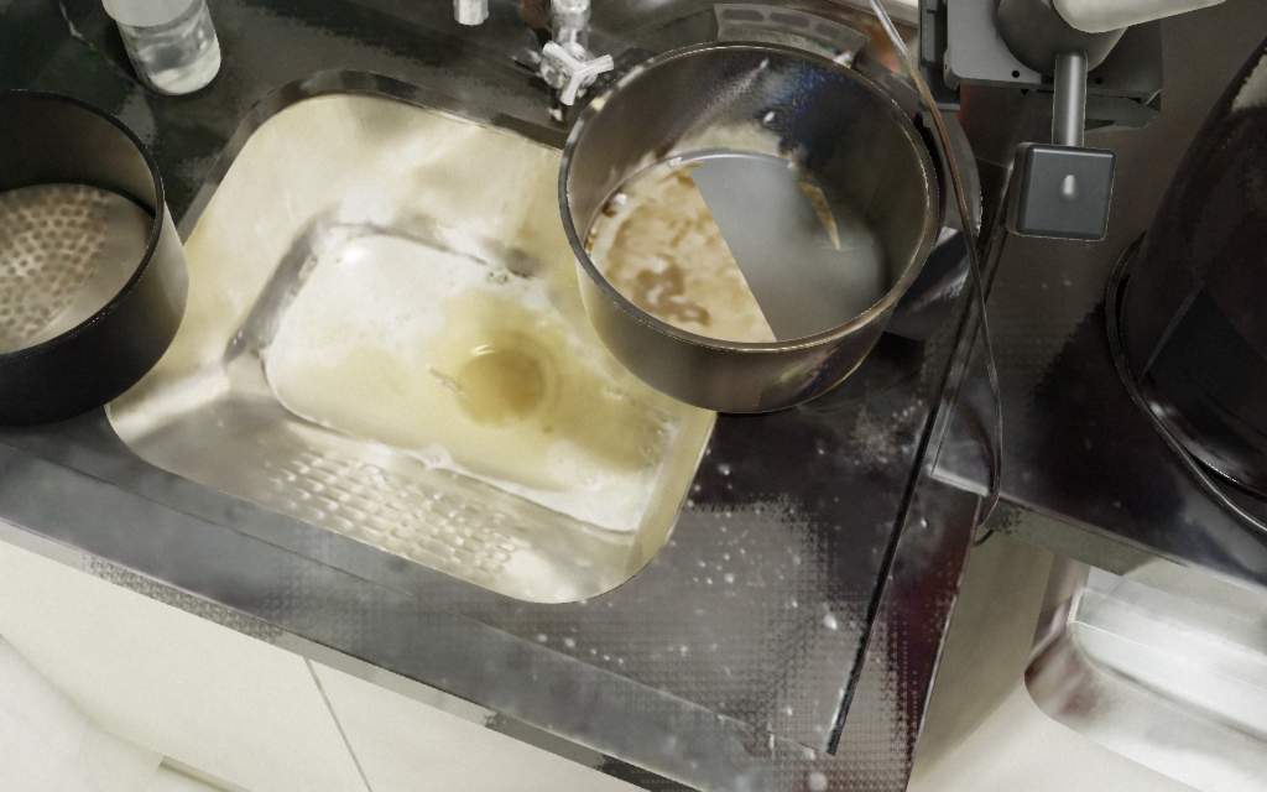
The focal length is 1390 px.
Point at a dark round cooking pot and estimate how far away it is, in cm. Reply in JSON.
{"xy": [816, 178], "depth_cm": 93.2}
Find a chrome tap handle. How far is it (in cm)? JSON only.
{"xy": [579, 67], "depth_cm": 91.5}
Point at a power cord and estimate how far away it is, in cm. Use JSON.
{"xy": [964, 219], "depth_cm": 70.7}
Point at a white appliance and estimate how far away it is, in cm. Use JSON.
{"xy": [1209, 729], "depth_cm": 87.2}
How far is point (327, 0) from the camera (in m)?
1.01
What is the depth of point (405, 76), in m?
0.98
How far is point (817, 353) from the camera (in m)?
0.79
